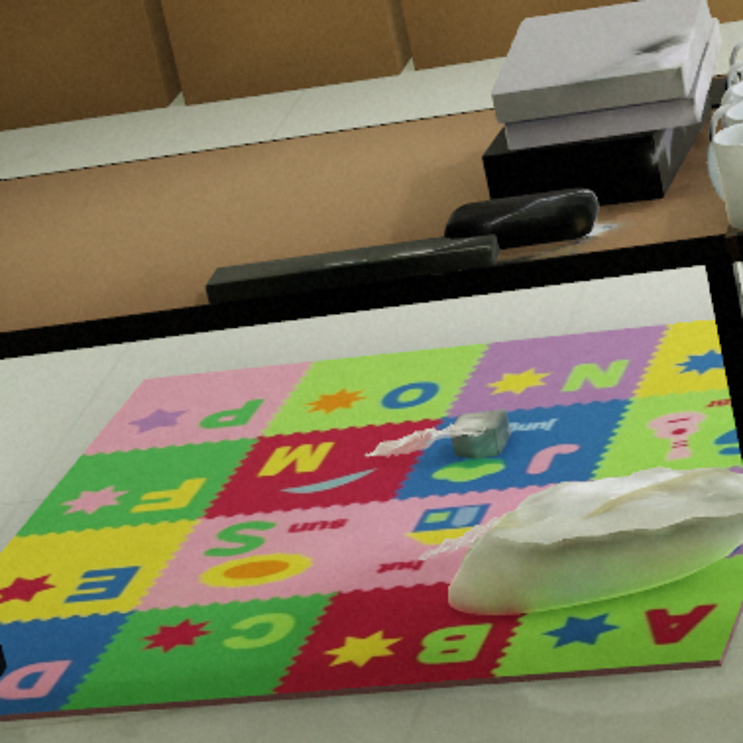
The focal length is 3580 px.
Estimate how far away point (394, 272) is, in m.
3.929
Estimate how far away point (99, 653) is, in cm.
488.6
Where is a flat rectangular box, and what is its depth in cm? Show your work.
Position in the image: (588, 79)
Edge pixels: (499, 72), (705, 42)
Size in the image = √((705 − 499)² + (72 − 42)²) = 208 px
Actual size ≈ 24.0 cm
Distance from the camera = focal length × actual size ÷ size in the image = 3580 × 24.0 ÷ 208 = 413.1 cm
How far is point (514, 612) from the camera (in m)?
4.728
